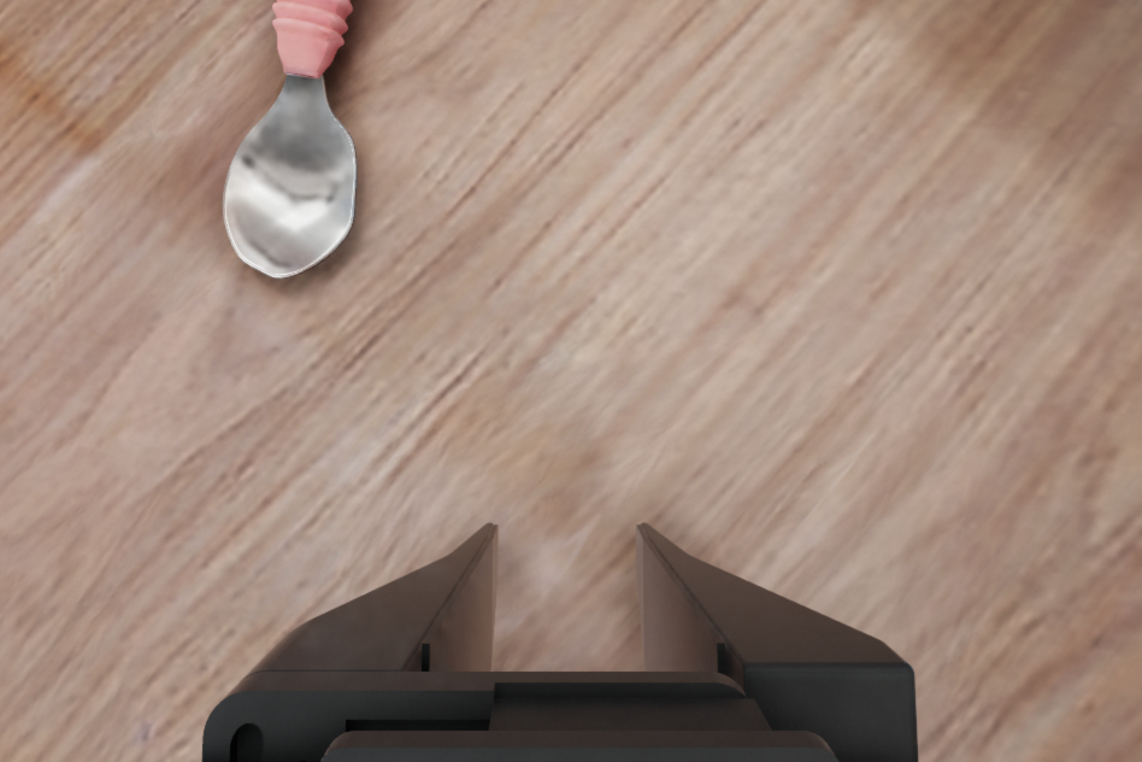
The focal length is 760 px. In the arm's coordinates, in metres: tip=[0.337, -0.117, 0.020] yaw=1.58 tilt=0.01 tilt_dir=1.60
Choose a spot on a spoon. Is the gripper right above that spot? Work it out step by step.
Spoon: at (306, 212)
Where the gripper would land: (566, 536)
Error right in the picture: about -0.063 m
Error up in the picture: about 0.078 m
Picture right, in the arm's axes = (cos(yaw), sin(yaw)) = (cos(1.58), sin(1.58)) = (-0.009, 1.000)
Picture up, in the arm's axes = (-sin(yaw), cos(yaw)) = (-1.000, -0.009)
Move = error right * picture right + error up * picture up = -0.063 * (-0.009, 1.000) + 0.078 * (-1.000, -0.009) = (-0.077, -0.064) m
New position = tip + move = (0.337, -0.117) + (-0.077, -0.064) = (0.260, -0.181) m
Length of the move = sqrt((-0.077)^2 + (-0.064)^2) = 0.100 m
Lined up (within 0.02 m)? 0.100 >= 0.02, so no
